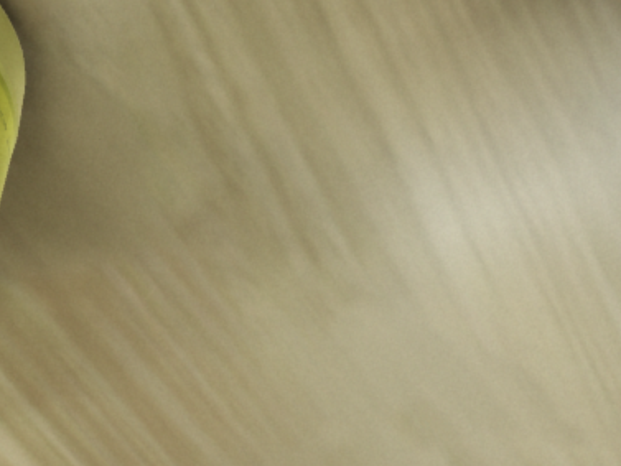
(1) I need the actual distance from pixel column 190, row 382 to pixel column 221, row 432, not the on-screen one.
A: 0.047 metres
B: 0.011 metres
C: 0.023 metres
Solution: C: 0.023 metres
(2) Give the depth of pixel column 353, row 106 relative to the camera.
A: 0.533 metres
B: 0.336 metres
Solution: B: 0.336 metres
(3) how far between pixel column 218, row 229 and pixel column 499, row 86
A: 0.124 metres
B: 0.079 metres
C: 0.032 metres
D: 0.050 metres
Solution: B: 0.079 metres
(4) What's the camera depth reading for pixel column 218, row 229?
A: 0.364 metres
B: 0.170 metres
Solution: A: 0.364 metres
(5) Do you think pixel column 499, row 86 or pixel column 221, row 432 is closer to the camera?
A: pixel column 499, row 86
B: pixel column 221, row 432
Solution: A: pixel column 499, row 86
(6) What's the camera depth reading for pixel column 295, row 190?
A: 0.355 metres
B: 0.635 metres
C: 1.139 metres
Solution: A: 0.355 metres
